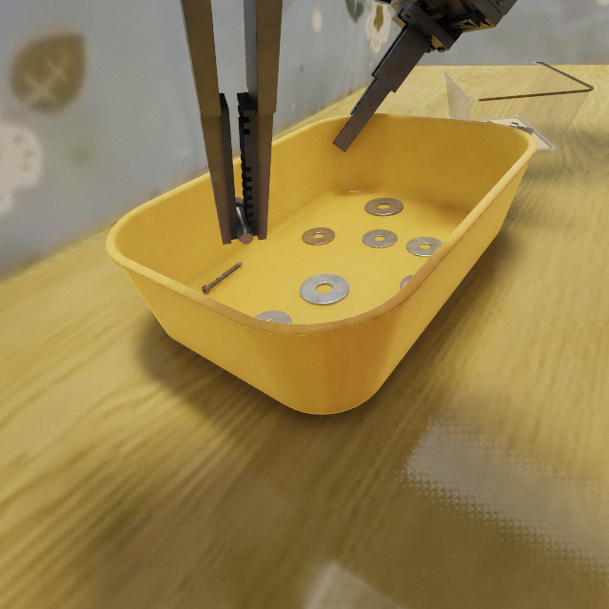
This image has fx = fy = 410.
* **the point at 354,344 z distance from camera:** 14.6cm.
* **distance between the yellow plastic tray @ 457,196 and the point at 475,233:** 12.1cm.
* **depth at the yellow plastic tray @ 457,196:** 31.1cm.
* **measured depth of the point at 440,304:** 21.6cm.
